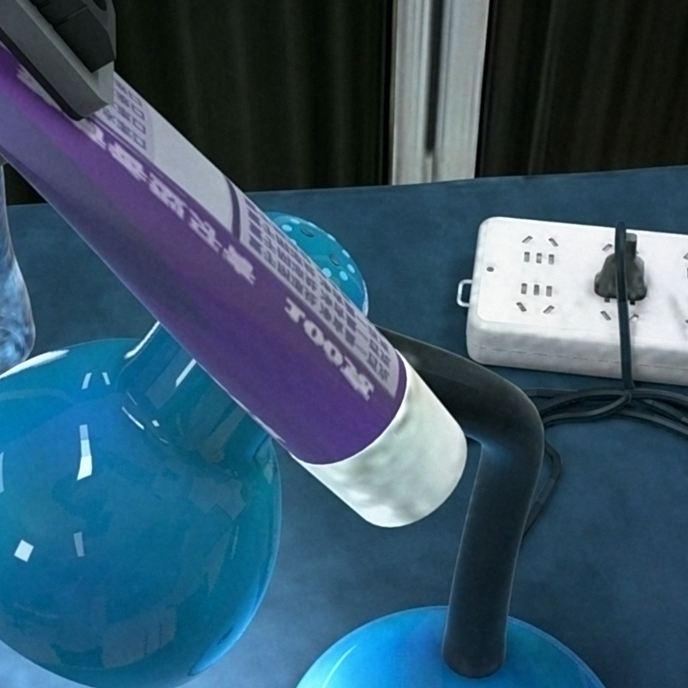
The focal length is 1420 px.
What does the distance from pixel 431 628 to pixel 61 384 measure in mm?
239

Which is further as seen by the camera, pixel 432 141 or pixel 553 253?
pixel 432 141

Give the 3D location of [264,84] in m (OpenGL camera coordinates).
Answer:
(-0.055, 0.179, -0.976)

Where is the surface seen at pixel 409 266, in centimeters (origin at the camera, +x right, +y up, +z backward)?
(3.6, 4.2, -77.9)

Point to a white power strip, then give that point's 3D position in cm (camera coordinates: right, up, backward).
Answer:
(552, 320), at (10.3, 1.2, -70.5)

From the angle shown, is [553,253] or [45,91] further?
[553,253]

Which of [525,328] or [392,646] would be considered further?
[525,328]

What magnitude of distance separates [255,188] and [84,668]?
68.1 cm

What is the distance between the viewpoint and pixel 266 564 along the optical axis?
0.414m

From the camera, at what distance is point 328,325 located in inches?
11.16

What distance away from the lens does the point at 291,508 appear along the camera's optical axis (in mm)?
656

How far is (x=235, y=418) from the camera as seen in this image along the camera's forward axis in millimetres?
380

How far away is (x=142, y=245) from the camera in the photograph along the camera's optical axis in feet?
0.809

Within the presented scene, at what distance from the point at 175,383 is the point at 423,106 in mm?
656

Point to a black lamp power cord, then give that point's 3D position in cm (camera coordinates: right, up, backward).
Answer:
(550, 399), at (10.0, -2.7, -68.9)

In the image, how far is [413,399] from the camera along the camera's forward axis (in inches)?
12.02

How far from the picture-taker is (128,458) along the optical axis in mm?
381

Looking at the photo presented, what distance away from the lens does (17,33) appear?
0.226 m

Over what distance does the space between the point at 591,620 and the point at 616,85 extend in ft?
1.738
